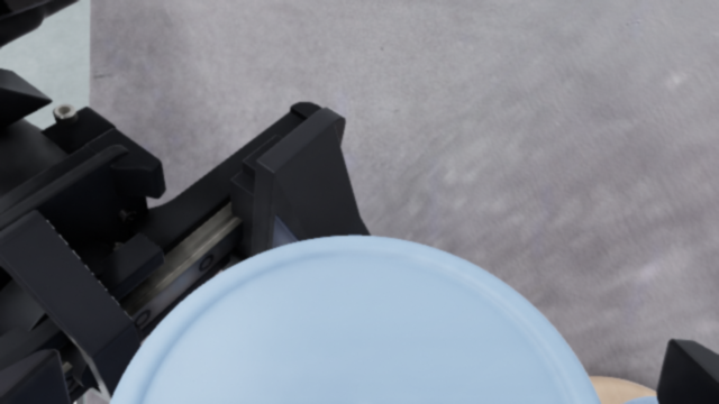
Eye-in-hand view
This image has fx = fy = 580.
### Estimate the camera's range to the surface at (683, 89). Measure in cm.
50.9 cm or so.

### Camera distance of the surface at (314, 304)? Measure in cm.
About 7.4 cm.

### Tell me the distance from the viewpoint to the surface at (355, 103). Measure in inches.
18.9 in, roughly.

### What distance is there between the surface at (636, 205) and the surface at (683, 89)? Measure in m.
They're about 0.143 m apart.

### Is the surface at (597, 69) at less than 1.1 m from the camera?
Yes.

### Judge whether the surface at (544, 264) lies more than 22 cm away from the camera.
Yes.

